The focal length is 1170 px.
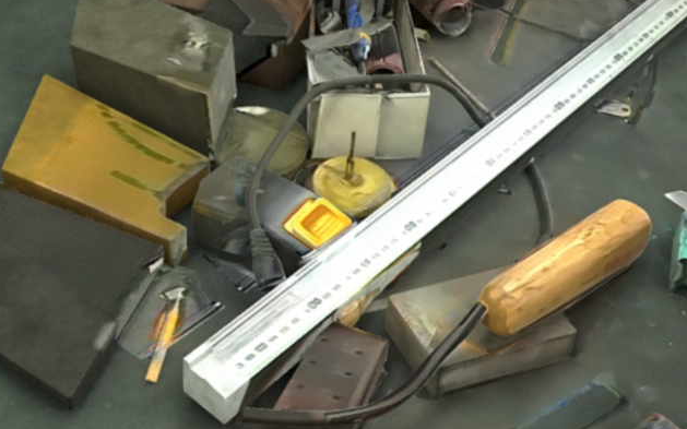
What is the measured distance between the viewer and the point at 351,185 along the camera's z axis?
31.94 inches

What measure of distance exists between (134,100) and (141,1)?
0.315 ft

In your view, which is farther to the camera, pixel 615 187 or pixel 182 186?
pixel 615 187

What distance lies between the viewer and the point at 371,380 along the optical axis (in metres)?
0.67

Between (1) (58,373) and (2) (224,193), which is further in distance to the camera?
(2) (224,193)

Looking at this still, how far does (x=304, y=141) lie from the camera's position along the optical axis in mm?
848

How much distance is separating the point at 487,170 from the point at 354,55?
0.15 m

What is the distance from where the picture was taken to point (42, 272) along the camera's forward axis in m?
0.72

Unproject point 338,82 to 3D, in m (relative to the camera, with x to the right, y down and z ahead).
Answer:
(-0.004, -0.091, 0.807)

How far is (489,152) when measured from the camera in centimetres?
83.2

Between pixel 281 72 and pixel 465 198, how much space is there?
0.650ft

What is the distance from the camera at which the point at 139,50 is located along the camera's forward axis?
2.724 ft

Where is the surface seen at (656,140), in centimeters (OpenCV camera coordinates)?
(24.2, -5.7, 90.4)

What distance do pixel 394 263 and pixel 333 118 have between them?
13.9 centimetres

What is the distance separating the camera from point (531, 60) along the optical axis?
3.212 ft

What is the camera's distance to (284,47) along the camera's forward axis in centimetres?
88.9

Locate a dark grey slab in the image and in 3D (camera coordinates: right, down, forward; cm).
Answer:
[73,297], at (-16.3, 5.0, 70.1)

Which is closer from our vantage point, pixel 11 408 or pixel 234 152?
pixel 11 408

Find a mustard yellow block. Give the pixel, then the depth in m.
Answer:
(44, 162), 0.783 m
